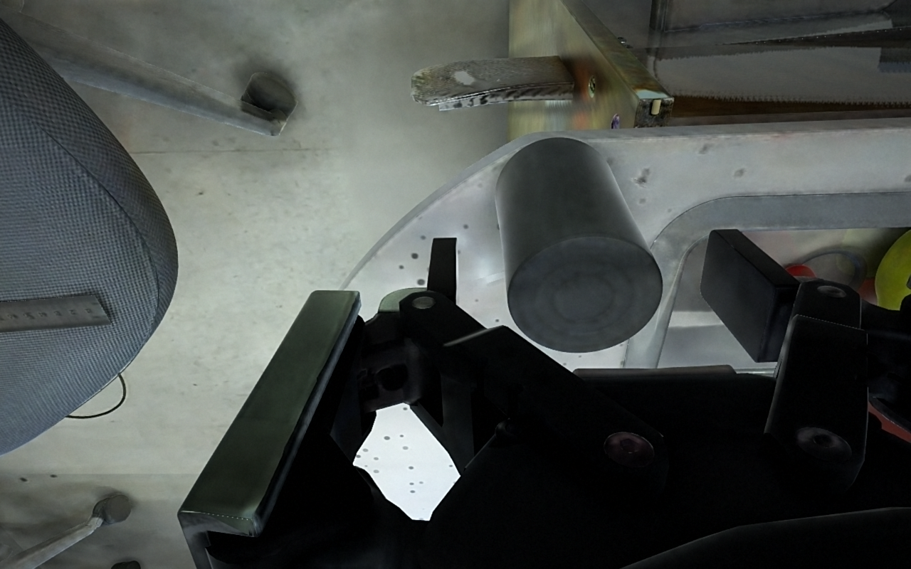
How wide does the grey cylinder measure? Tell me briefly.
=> 0.041 metres wide.
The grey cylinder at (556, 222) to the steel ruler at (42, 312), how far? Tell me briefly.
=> About 0.360 metres, straight-line.
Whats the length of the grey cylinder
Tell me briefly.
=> Looks like 0.071 metres.
